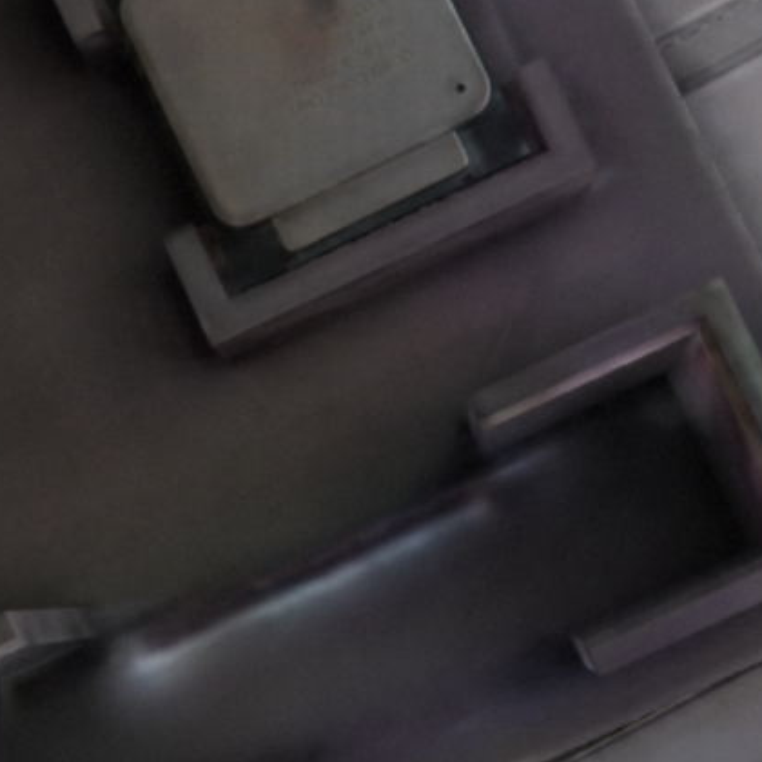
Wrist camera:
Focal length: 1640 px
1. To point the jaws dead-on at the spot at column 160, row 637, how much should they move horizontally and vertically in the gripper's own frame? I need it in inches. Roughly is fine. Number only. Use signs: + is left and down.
(2, 2)
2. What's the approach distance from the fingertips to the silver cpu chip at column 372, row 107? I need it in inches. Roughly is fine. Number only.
5
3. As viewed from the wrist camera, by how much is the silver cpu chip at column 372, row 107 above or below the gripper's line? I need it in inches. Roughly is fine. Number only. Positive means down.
-1
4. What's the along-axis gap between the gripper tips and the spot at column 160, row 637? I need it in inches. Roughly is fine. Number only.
5
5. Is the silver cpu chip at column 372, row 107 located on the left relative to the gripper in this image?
Yep
